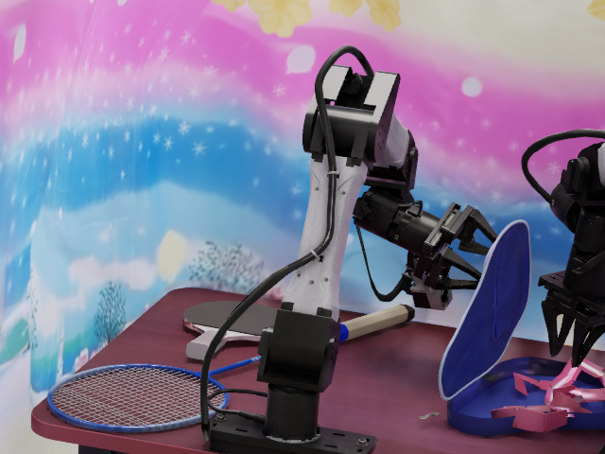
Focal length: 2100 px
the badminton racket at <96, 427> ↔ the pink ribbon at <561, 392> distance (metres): 0.61
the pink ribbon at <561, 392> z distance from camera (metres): 2.70
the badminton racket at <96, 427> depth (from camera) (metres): 2.53
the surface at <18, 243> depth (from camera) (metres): 2.53
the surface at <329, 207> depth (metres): 2.48
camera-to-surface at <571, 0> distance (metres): 2.77
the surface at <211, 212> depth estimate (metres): 3.07
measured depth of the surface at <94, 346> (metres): 2.86
